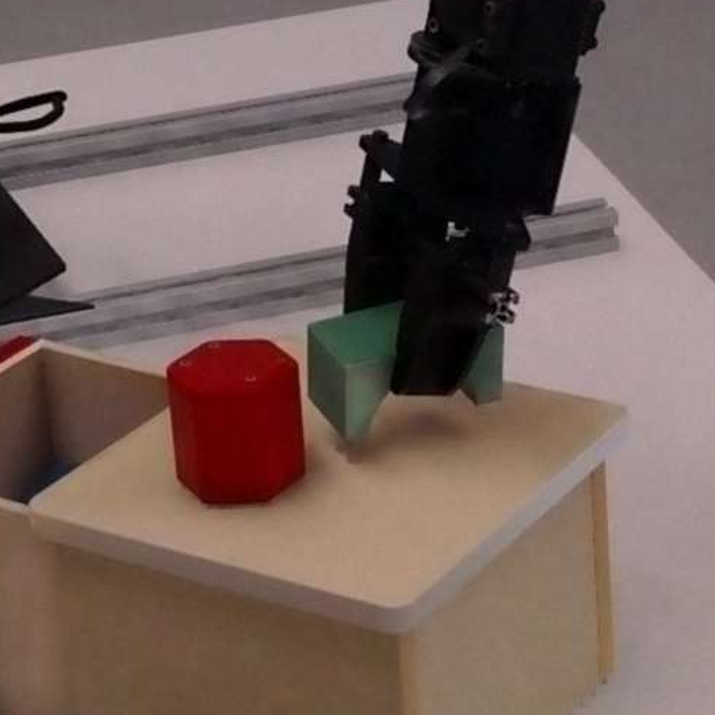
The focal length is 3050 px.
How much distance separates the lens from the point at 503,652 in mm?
1005

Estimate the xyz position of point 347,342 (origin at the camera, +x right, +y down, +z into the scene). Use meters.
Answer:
(-0.003, -0.005, 0.997)

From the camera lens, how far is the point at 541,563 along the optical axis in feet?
3.34

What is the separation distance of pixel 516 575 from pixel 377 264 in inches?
4.42

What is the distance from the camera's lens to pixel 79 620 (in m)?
1.02

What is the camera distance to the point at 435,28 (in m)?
0.95

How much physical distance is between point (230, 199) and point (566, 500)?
0.52 m

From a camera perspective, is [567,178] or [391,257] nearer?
[391,257]

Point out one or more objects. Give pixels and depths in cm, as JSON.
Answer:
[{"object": "green block", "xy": [340, 362], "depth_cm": 98.7}, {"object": "red hexagonal block", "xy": [219, 403], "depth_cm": 97.2}]

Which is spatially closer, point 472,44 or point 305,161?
point 472,44

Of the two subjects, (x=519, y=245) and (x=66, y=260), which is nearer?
(x=519, y=245)

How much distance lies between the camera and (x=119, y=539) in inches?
38.48

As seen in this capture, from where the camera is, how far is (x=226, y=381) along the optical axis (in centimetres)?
97.4

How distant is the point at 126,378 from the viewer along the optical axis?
1.13 metres

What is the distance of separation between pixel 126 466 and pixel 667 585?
0.754 feet

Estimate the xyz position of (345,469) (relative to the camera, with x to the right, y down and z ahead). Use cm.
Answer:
(-0.4, 3.7, 100.8)

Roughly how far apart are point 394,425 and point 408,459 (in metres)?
0.03

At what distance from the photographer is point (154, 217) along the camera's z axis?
1.50 metres
